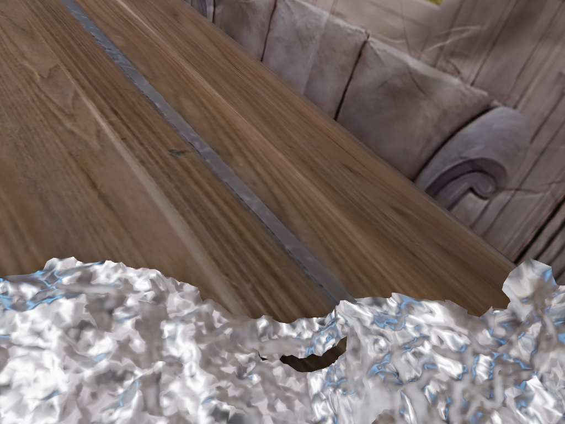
[request] I'm trying to tell which is farther from the camera, the surface at (164, 26) or the surface at (188, 120).
a: the surface at (188, 120)
b: the surface at (164, 26)
[reply] b
[request] Could you estimate how far the surface at (408, 150) is from the camera?
a: 9.2 cm
b: 31.4 cm
c: 17.0 cm
d: 58.1 cm
[reply] d
[request] Which is closest to the camera between the surface at (496, 138) and the surface at (174, 220)?
a: the surface at (496, 138)
b: the surface at (174, 220)
[reply] b
[request] Guess how far the surface at (213, 22) is from the lens.
a: 57.0 cm
b: 83.2 cm
[reply] b
[request] camera to the surface at (125, 176) distance pls
a: 286.0 cm
b: 35.0 cm
c: 142.0 cm
d: 70.5 cm
[reply] b
[request] What's the straight distance from the surface at (174, 220) over to the surface at (188, 120)?
a: 12.0 cm
b: 17.6 cm
[reply] b
